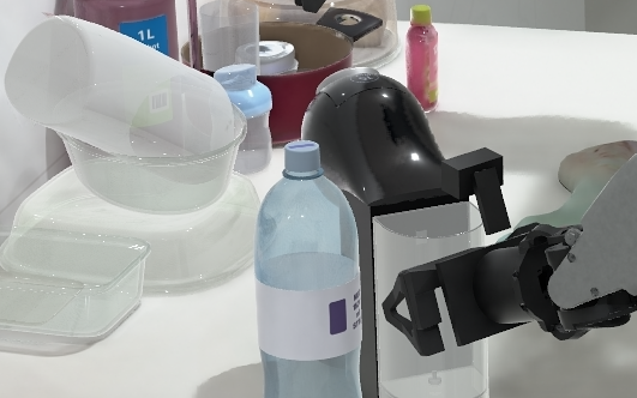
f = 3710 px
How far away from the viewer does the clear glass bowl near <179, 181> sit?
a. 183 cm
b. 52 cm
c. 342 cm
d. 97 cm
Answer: c. 342 cm
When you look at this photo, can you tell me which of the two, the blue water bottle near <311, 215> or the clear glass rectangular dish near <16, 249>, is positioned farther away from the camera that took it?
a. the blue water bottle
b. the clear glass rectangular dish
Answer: b. the clear glass rectangular dish
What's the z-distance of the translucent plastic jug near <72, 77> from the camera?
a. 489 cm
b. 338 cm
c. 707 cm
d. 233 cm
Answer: b. 338 cm
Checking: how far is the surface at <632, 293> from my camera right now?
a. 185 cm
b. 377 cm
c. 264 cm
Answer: c. 264 cm
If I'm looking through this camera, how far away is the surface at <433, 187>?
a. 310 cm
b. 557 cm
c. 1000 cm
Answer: a. 310 cm
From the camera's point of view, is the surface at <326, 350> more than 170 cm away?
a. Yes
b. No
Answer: a. Yes
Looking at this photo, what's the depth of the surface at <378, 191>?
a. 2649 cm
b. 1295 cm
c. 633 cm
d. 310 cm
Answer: d. 310 cm
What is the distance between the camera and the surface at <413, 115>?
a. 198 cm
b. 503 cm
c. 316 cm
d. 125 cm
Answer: c. 316 cm
